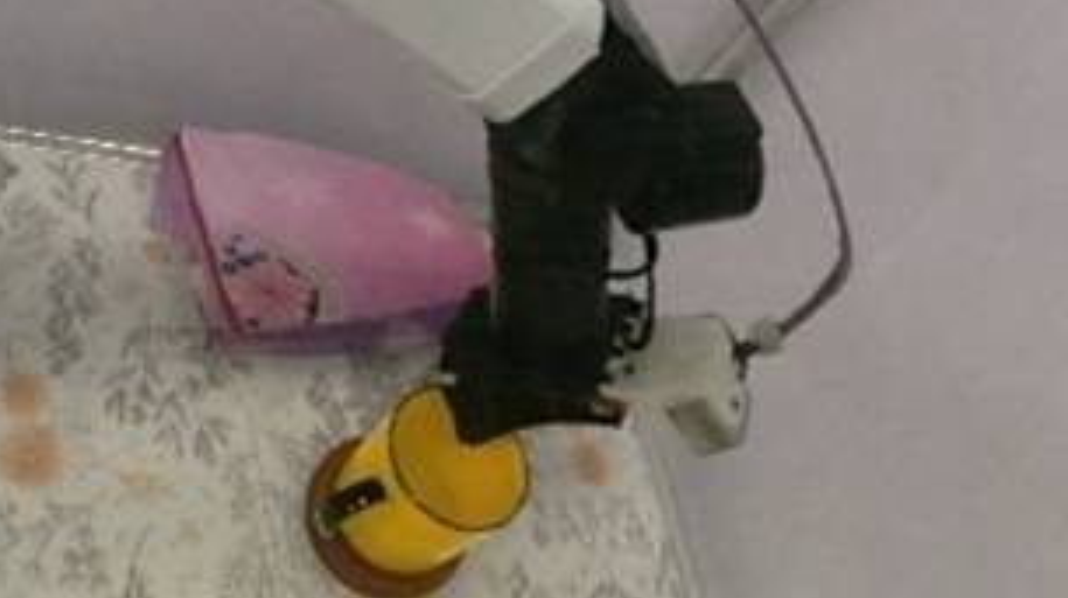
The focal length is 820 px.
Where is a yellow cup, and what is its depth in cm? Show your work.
Location: (425, 522)
Edges: (359, 447), (493, 529)
Apparent span = sqrt((493 - 359)^2 + (529 - 447)^2) = 157 px
Physical span: about 8.8 cm
Distance = focal length * physical span / apparent span = 820 * 8.8 / 157 = 46.0 cm
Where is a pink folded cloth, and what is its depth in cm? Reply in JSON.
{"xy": [281, 218], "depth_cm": 53.8}
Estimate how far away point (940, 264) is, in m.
0.47
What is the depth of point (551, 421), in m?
0.42
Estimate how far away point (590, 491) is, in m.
0.61
